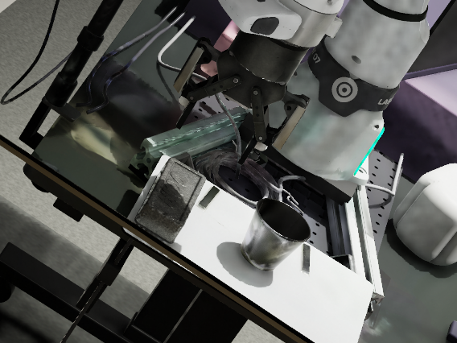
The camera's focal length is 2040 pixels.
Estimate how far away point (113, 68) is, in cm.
268.1
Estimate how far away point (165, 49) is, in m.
2.81
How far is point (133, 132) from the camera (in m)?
2.57
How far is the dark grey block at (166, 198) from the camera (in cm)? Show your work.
Real span ≈ 5.4 cm
Opposite edges: (149, 189), (190, 210)
Span in the image = √((190 - 149)² + (210 - 189)²) = 46 px
Depth = focal length × real span / span in the image = 2040 × 5.4 / 46 = 239.5 cm
